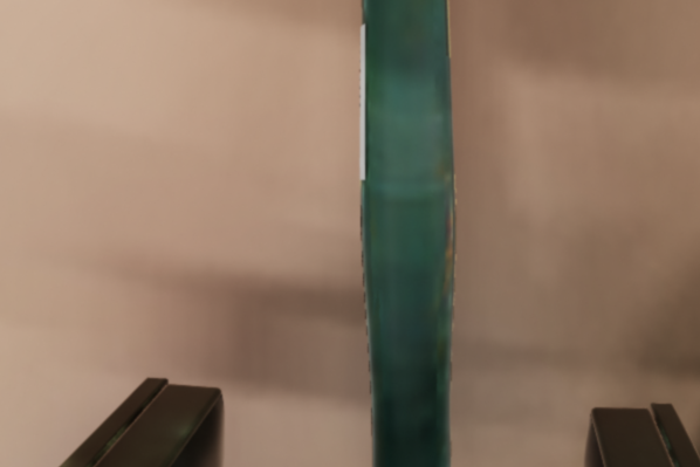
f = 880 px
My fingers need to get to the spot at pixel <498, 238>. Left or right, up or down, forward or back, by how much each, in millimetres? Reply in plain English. To get to the spot at pixel <498, 238>: 17 millimetres right, 25 millimetres up and 44 millimetres forward.
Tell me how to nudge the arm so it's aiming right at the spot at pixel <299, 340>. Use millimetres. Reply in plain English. The move is 31 millimetres left and 0 millimetres up.
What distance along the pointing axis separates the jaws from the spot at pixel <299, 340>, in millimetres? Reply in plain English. 40 millimetres more.
